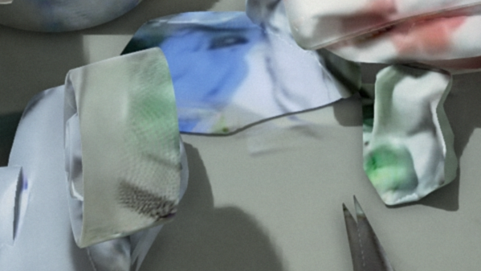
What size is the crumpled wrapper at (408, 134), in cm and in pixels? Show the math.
True size ≈ 7.3 cm
Opposite edges: (404, 63), (412, 200)
Size in pixels = sqrt((412 - 404)^2 + (200 - 63)^2) = 137 px
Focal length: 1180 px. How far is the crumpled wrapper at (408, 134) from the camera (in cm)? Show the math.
Depth = focal length * true size / size in pixels = 1180 * 7.3 / 137 = 62.9 cm
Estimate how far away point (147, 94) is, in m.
0.480
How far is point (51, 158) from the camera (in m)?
0.570
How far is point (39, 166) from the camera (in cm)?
57.0
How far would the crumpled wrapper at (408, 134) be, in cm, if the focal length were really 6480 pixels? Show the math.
Depth = focal length * true size / size in pixels = 6480 * 7.3 / 137 = 345.3 cm
